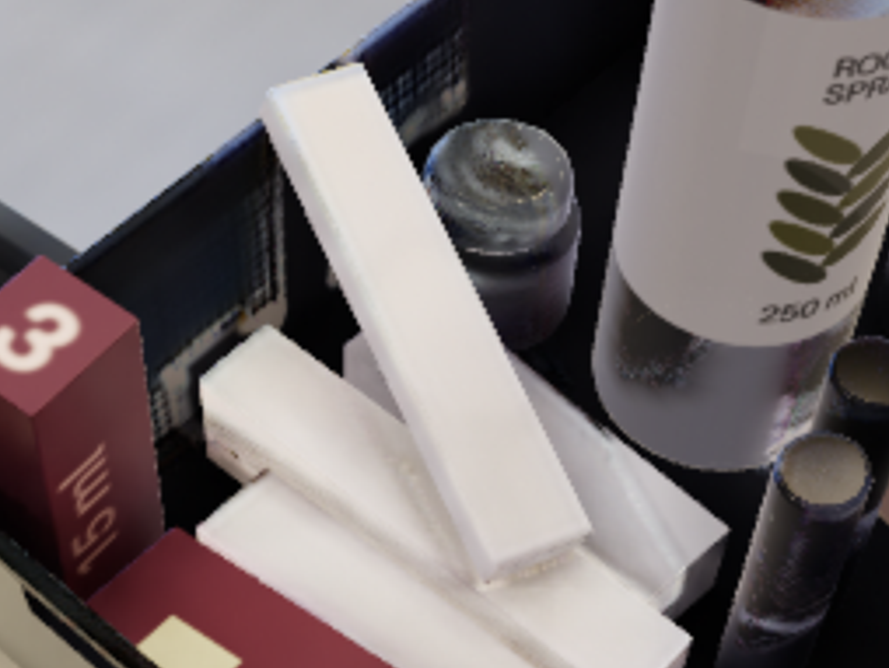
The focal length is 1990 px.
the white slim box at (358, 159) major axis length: 98 mm.
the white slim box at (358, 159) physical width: 21 mm.
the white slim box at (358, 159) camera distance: 359 mm.
